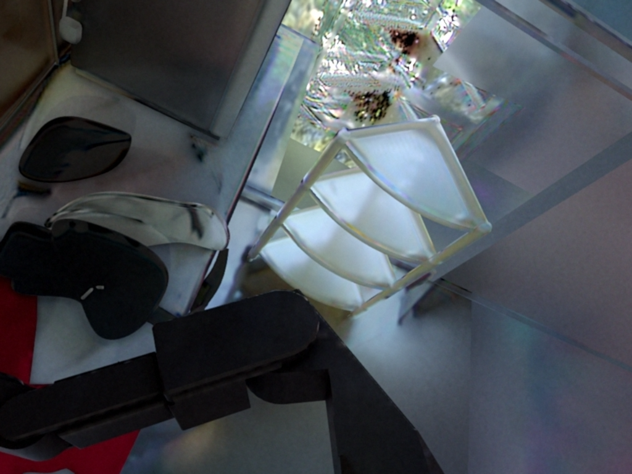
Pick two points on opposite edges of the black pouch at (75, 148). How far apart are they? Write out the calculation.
Real size ≈ 11.3 cm
Opposite edges: (75, 116), (75, 180)
Apparent size = 180 - 116 = 64 px
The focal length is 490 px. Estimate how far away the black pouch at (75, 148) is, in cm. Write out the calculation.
Distance from the camera = focal length × real size / apparent size = 490 × 11.3 / 64 = 86.5 cm
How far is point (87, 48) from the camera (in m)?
0.925
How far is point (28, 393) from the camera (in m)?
0.472
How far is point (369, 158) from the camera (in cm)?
127.8
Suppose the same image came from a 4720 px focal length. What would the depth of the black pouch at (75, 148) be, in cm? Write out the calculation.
Distance from the camera = focal length × real size / apparent size = 4720 × 11.3 / 64 = 833.4 cm
